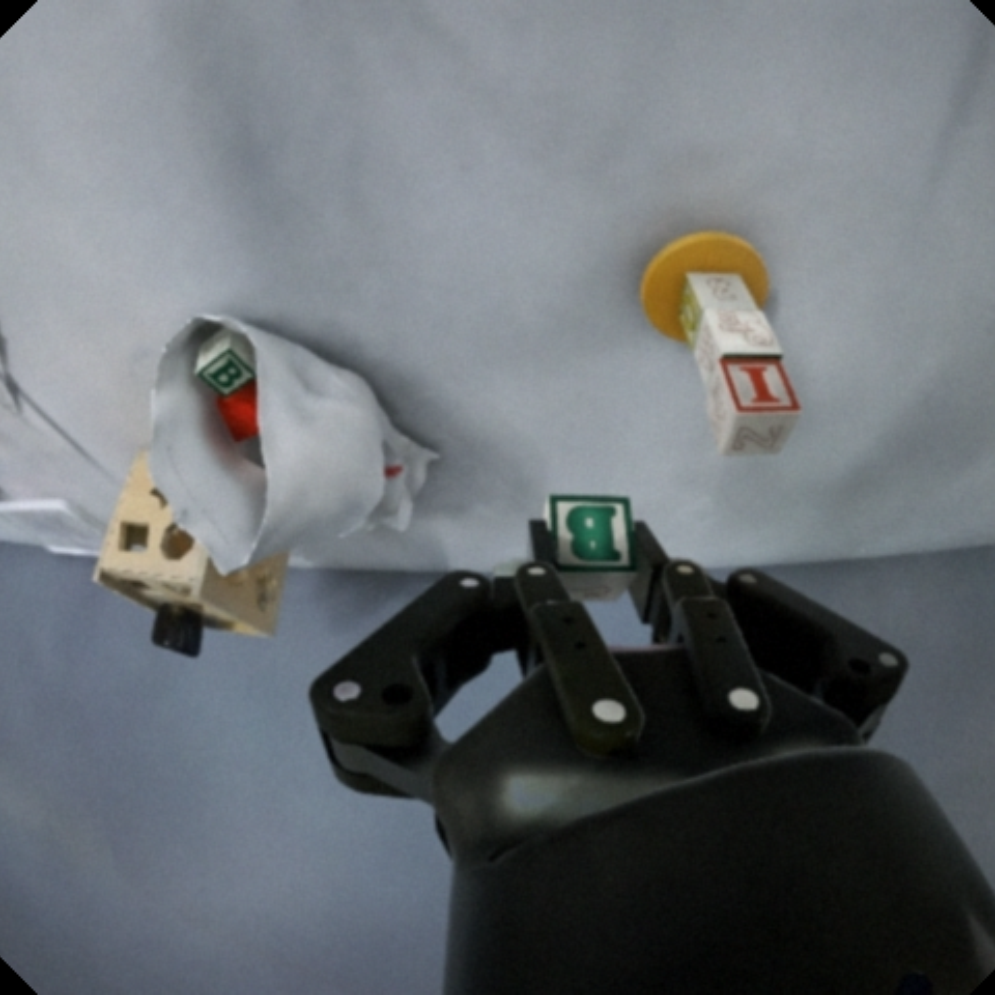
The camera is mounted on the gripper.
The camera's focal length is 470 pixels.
Projected onto the approach axis, the distance from the fingertips to the alphabet block at (x=759, y=396) comes to 1.1cm.
The straight-line distance between the gripper tips and the white bag at (x=343, y=444) is 15.7cm.
The displacement from the fingertips to the yellow-orange disc at (x=670, y=285) in the end-effector frame is 5.4cm right, 10.5cm up and 8.0cm forward.
To point right at the alphabet block at (x=759, y=396), I need to shift 7.1cm right and 5.7cm up.
